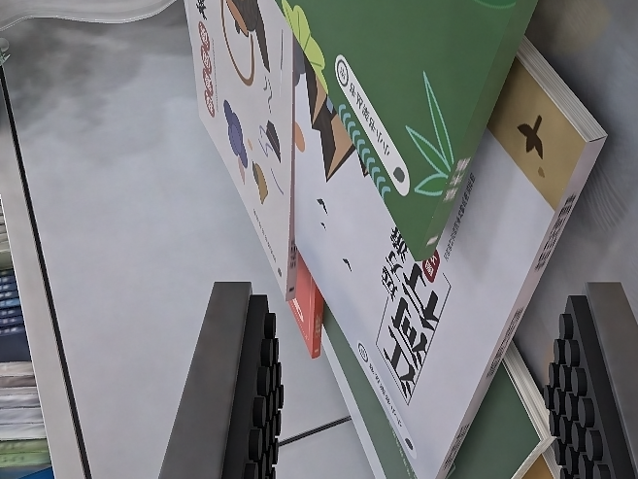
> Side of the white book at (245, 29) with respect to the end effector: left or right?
left
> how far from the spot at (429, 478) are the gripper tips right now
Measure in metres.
0.248
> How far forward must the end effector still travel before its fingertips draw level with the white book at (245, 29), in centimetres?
27.9
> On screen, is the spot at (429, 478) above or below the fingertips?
below
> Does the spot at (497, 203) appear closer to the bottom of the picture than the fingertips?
no
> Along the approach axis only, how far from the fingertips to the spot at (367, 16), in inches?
5.7
